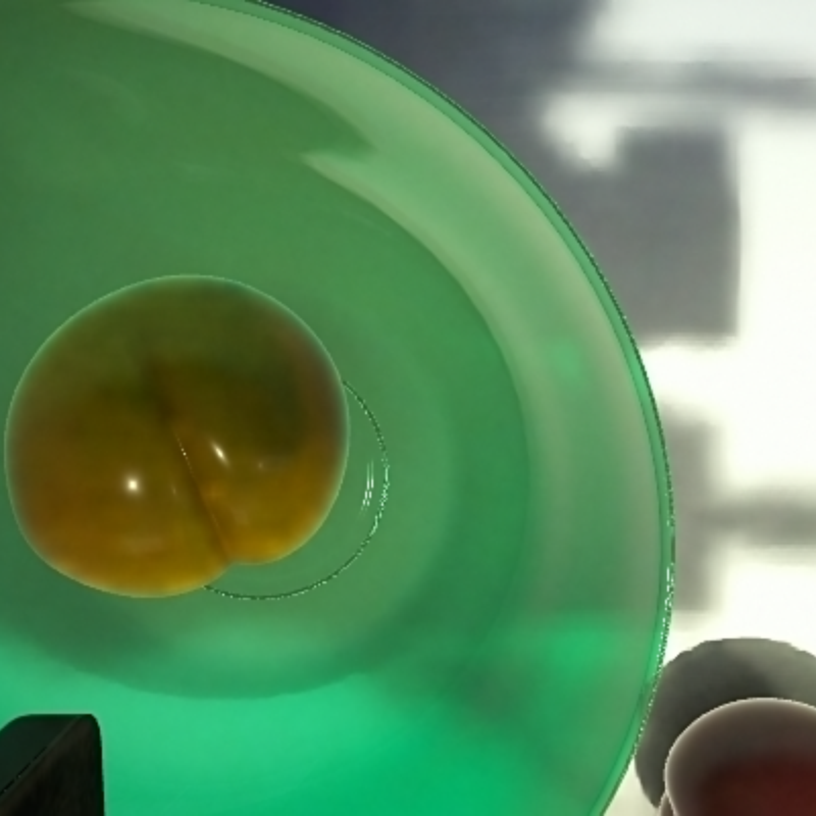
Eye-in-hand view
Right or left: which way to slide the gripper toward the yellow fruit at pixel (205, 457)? left
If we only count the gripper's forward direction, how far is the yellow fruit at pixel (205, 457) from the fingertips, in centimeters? 5.4 centimeters ahead.
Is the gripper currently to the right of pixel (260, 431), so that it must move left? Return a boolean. True
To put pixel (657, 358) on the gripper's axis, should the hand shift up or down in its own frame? Shift up.
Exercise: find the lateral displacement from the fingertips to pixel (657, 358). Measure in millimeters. Just about 39 millimeters to the right.
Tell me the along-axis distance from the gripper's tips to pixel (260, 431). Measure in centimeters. Pixel (260, 431) is 5.7 centimeters ahead.
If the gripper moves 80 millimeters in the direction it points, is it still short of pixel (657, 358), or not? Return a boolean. True
